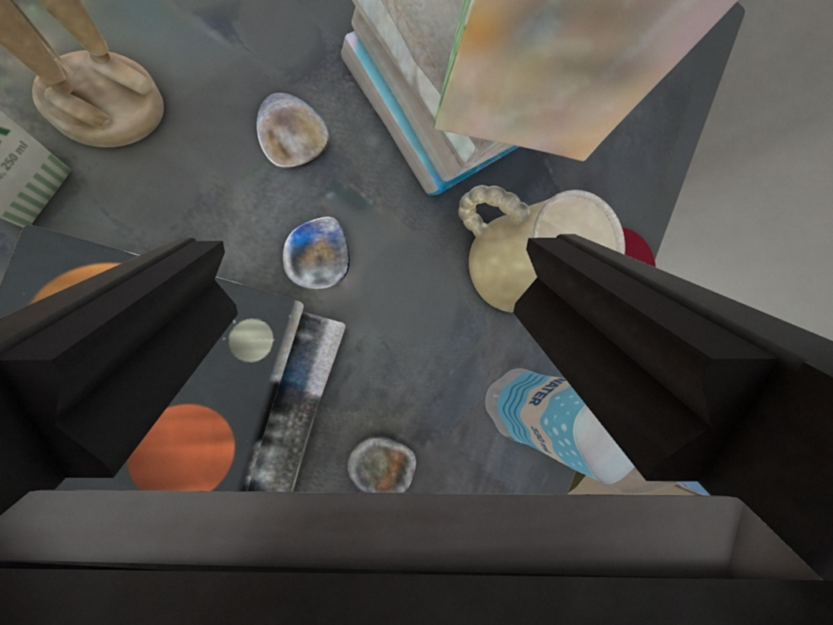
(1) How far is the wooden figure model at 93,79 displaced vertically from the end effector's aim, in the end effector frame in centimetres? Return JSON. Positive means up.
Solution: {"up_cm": 7.0}
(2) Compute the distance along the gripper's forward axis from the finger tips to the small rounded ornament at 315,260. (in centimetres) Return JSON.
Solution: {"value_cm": 17.0}
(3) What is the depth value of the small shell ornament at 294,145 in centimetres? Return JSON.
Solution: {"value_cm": 28.4}
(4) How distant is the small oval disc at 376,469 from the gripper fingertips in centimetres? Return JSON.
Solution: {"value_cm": 23.3}
